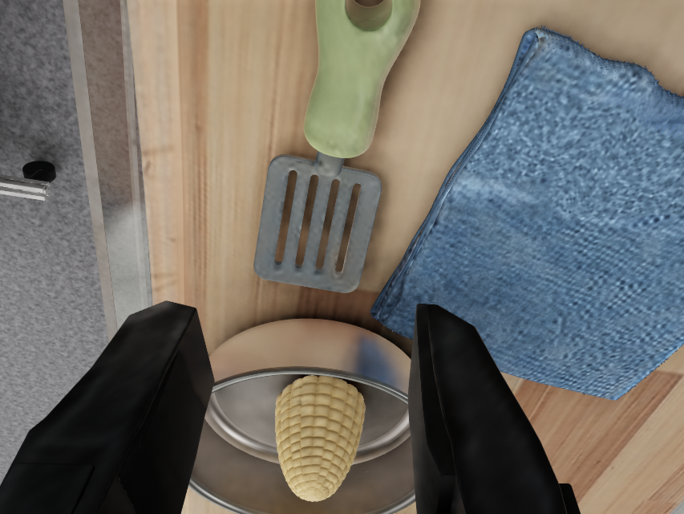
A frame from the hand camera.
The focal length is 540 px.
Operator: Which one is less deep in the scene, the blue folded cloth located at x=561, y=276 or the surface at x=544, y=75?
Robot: the surface at x=544, y=75
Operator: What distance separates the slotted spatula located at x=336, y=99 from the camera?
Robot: 12.4 cm
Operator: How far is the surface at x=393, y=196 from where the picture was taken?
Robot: 16.1 cm
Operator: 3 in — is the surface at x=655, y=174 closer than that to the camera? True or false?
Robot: false
